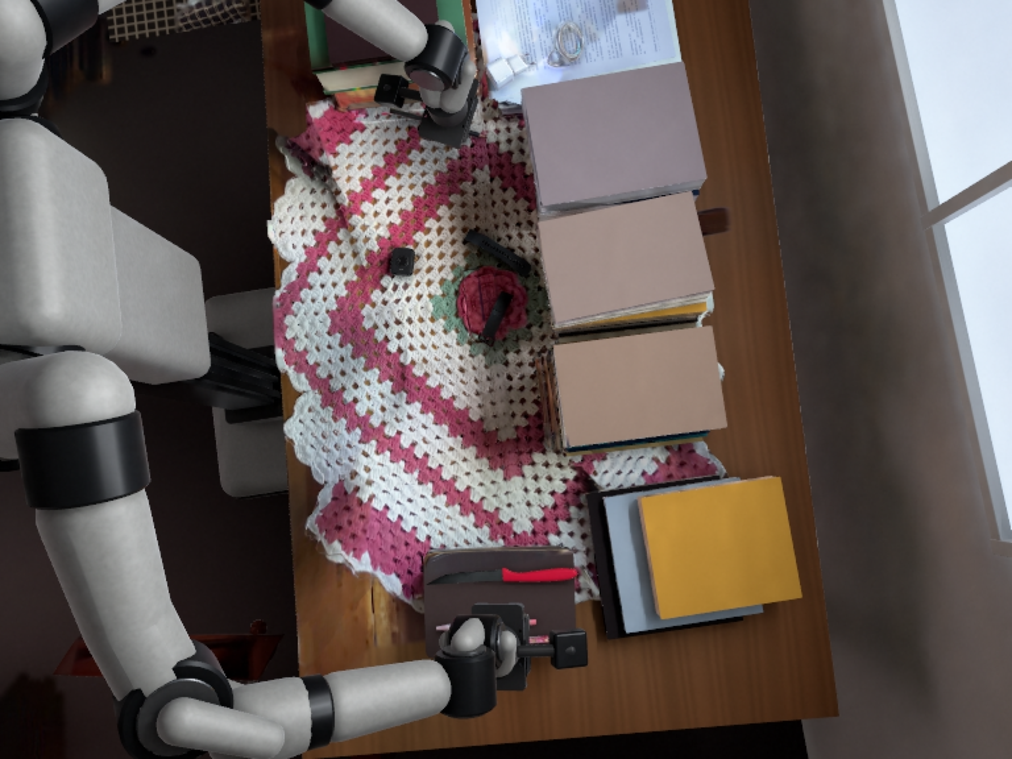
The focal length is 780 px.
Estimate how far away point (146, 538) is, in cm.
62.2
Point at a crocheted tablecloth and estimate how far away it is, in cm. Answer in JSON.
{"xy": [384, 522], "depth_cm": 118.6}
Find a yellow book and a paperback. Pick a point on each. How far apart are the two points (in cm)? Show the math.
Yellow book: pixel (693, 538), depth ≈ 109.7 cm
Paperback: pixel (651, 243), depth ≈ 104.4 cm
Difference across the image ≈ 41.2 cm
Depth difference = 109.7 − 104.4 = 5.3 cm
Distance = √(difference across the image² + depth difference²) = √(41.2² + 5.3²) = 41.5 cm
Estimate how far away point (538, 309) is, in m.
1.22
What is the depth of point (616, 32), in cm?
121.1
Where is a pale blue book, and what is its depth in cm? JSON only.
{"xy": [634, 585], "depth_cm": 112.7}
